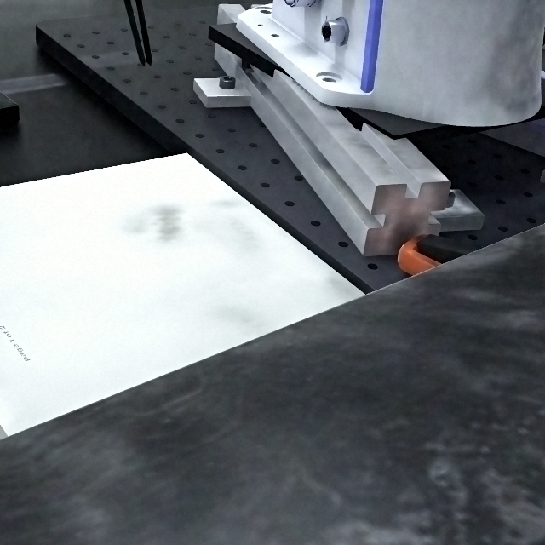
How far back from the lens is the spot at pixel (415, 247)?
0.499 metres
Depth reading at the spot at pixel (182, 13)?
0.847 metres
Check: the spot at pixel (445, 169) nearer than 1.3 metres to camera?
yes
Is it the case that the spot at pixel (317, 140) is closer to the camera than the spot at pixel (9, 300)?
no
